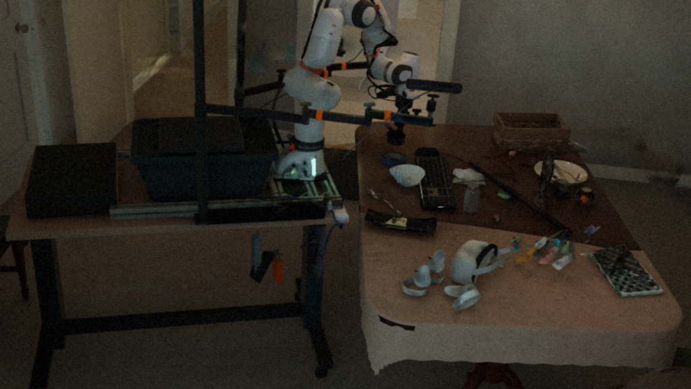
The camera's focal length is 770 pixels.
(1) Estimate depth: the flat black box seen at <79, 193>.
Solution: The camera is 2.65 m from the flat black box seen at <79, 193>.
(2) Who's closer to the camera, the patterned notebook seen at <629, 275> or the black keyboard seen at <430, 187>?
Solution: It's the patterned notebook.
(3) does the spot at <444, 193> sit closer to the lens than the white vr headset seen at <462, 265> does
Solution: no
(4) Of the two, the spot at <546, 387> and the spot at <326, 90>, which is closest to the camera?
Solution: The spot at <326, 90>, it seems.
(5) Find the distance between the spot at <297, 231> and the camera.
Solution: It's about 4.22 m away.
